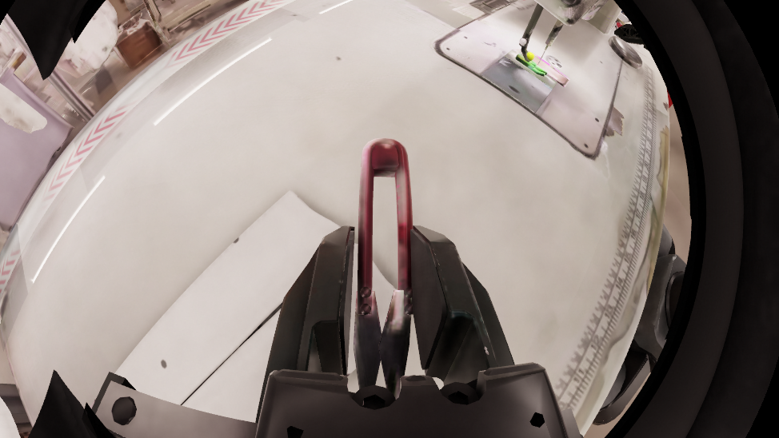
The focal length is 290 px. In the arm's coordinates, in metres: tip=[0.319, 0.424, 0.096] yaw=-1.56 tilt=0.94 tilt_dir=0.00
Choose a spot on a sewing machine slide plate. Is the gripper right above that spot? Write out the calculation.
Sewing machine slide plate: pixel (517, 81)
Going straight down, the gripper lands at: (377, 265)
Gap right in the picture ≈ 0.129 m
Gap up in the picture ≈ 0.169 m
Picture right, in the arm's axes = (cos(yaw), sin(yaw)) = (cos(-1.56), sin(-1.56)) = (0.011, -1.000)
Picture up, in the arm's axes = (-sin(yaw), cos(yaw)) = (1.000, 0.011)
Move = gap right * picture right + gap up * picture up = 0.129 * (0.011, -1.000) + 0.169 * (1.000, 0.011) = (0.170, -0.127) m
Goal = tip + move = (0.319, 0.424) + (0.170, -0.127) = (0.489, 0.297) m
Length of the move = sqrt(0.170^2 + (-0.127)^2) = 0.212 m
Lined up (within 0.02 m)? 0.212 >= 0.02, so no
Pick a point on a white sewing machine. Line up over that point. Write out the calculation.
White sewing machine: pixel (525, 26)
Going straight down, the gripper lands at: (377, 265)
Gap right in the picture ≈ 0.184 m
Gap up in the picture ≈ 0.293 m
Picture right, in the arm's axes = (cos(yaw), sin(yaw)) = (cos(-1.56), sin(-1.56)) = (0.011, -1.000)
Picture up, in the arm's axes = (-sin(yaw), cos(yaw)) = (1.000, 0.011)
Move = gap right * picture right + gap up * picture up = 0.184 * (0.011, -1.000) + 0.293 * (1.000, 0.011) = (0.295, -0.181) m
Goal = tip + move = (0.319, 0.424) + (0.295, -0.181) = (0.614, 0.243) m
Length of the move = sqrt(0.295^2 + (-0.181)^2) = 0.346 m
Lined up already (within 0.02 m)? 0.346 >= 0.02, so no
